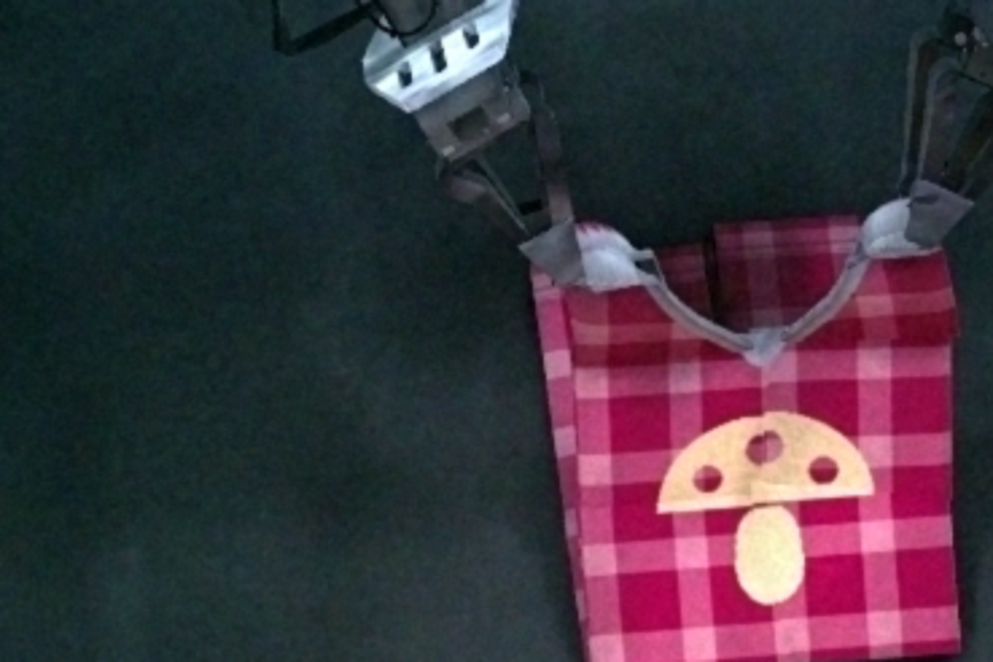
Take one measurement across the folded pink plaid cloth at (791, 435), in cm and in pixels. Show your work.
Actual span ≈ 17.8 cm
Edge pixels: (557, 461), (949, 418)
Span in the image = √((949 − 557)² + (461 − 418)²) = 394 px
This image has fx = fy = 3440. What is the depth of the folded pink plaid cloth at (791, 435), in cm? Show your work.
Distance = focal length × actual span / span in the image = 3440 × 17.8 / 394 = 155.4 cm
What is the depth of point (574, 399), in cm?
147.4
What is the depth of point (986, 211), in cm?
160.2
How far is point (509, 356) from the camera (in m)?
1.562
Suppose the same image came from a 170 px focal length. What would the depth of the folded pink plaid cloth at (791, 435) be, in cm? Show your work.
Distance = focal length × actual span / span in the image = 170 × 17.8 / 394 = 7.7 cm
